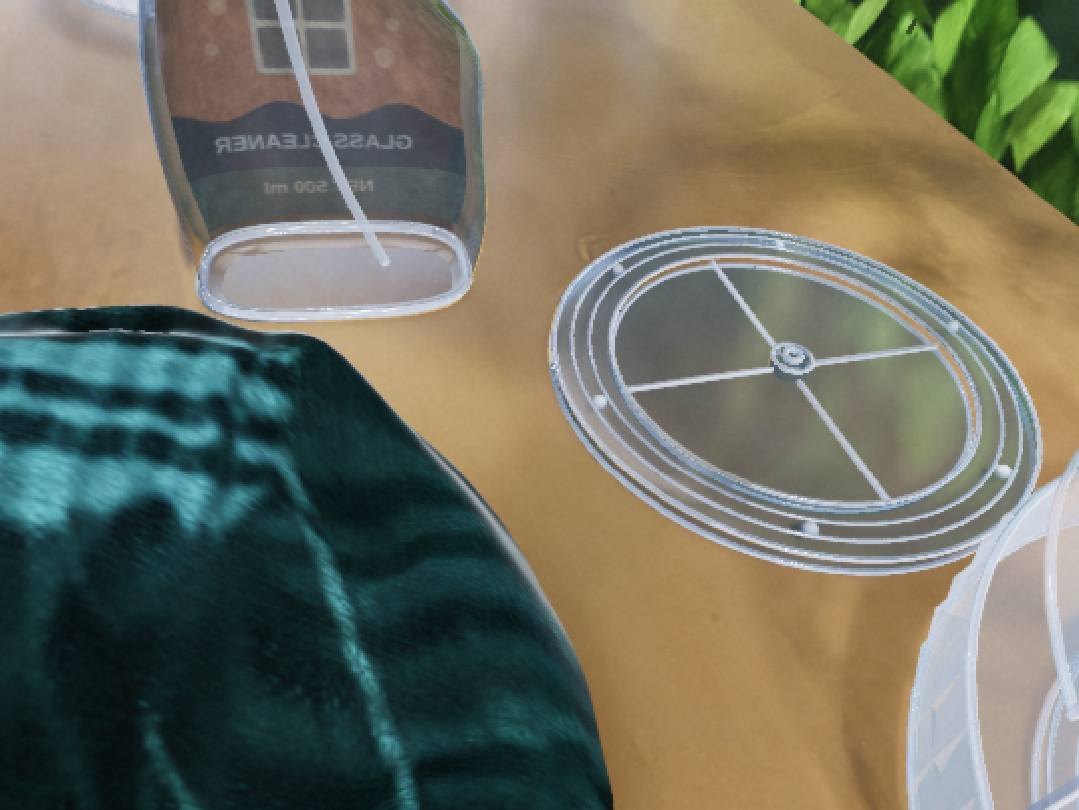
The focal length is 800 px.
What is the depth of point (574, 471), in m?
0.235
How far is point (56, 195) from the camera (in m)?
0.305
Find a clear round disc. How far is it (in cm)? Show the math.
Location: (722, 402)
Edge pixels: (553, 321), (1037, 482)
Size in the image = sqrt((1037 - 553)^2 + (482 - 321)^2) = 510 px
Real size ≈ 16.0 cm
Depth = focal length * real size / size in the image = 800 * 16.0 / 510 = 25.1 cm
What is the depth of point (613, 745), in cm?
17.9
